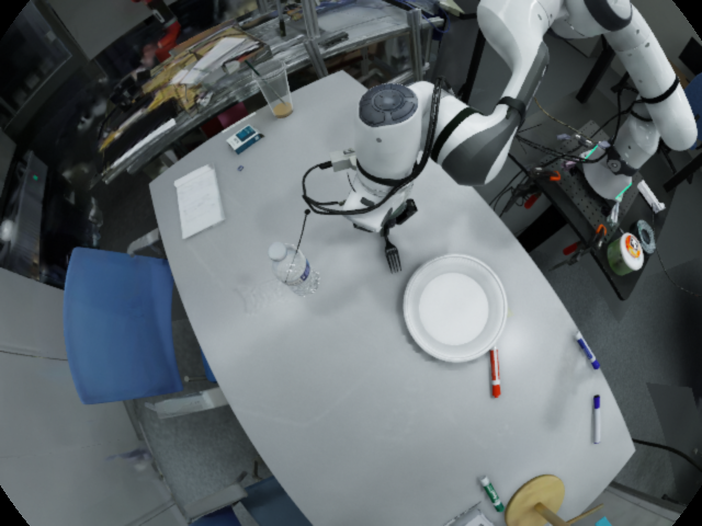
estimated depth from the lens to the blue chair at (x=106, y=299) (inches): 24.6
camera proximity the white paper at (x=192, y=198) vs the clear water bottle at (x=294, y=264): clear water bottle
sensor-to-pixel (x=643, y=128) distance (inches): 14.5
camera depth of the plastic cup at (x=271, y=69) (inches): 24.7
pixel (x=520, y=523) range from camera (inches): 14.8
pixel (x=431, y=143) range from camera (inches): 12.8
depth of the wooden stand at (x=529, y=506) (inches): 15.4
